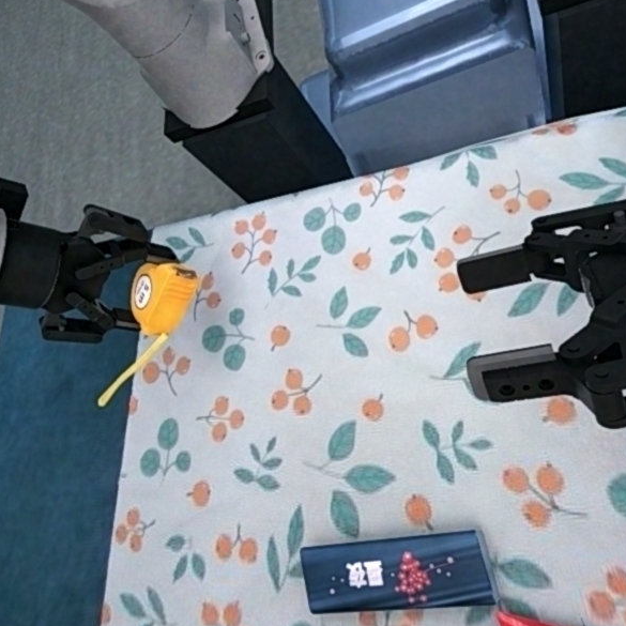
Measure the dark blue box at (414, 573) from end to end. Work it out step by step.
Real span ≈ 16.1 cm
Edges: (305, 585), (492, 566)
Span in pixels = sqrt((492 - 305)^2 + (585 - 566)^2) = 188 px
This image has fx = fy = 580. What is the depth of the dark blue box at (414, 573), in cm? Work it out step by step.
Depth = focal length * real span / span in pixels = 580 * 16.1 / 188 = 49.7 cm
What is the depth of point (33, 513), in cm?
76.0
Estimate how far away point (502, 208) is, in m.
0.59
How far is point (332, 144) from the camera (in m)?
1.07
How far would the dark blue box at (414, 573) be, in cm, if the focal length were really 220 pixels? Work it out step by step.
Depth = focal length * real span / span in pixels = 220 * 16.1 / 188 = 18.8 cm
